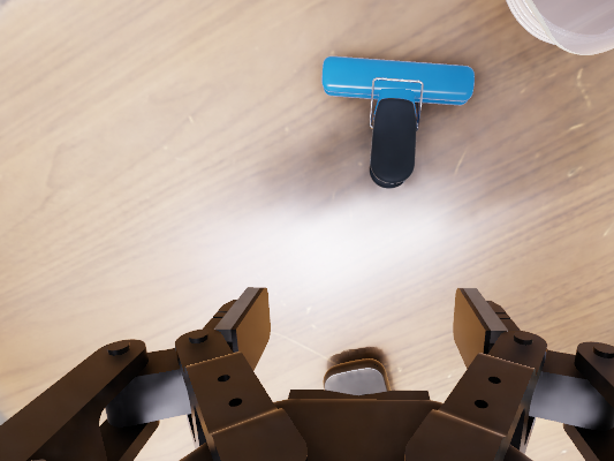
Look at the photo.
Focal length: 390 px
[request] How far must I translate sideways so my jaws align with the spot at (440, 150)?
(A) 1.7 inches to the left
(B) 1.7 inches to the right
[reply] B
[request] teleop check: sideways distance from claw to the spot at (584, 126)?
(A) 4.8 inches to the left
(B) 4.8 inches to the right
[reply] B
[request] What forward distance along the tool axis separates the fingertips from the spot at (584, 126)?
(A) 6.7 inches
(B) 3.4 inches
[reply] B
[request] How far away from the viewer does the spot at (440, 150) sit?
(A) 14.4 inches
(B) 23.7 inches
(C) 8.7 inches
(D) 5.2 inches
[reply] C
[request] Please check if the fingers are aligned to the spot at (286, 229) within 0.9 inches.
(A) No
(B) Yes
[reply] A
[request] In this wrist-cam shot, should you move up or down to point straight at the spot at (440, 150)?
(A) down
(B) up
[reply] B
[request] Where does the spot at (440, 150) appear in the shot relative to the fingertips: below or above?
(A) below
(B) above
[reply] B
